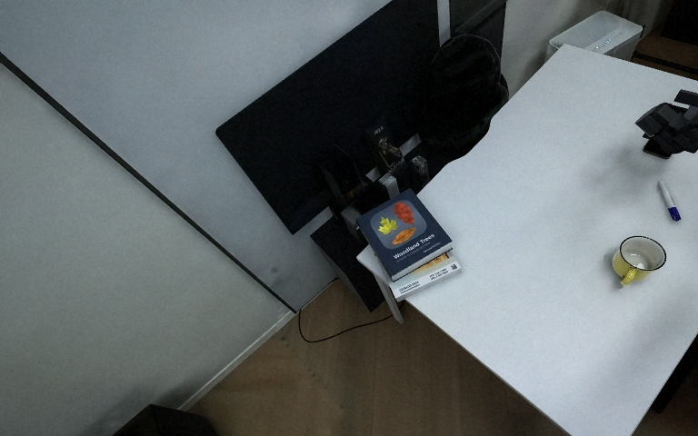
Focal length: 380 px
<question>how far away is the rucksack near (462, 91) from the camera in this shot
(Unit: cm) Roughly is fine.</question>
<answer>around 136 cm</answer>
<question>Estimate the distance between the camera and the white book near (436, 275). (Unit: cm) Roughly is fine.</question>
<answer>around 110 cm</answer>
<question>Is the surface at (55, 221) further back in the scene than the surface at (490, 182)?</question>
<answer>no</answer>
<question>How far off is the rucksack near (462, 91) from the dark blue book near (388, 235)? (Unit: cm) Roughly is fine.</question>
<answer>around 62 cm</answer>
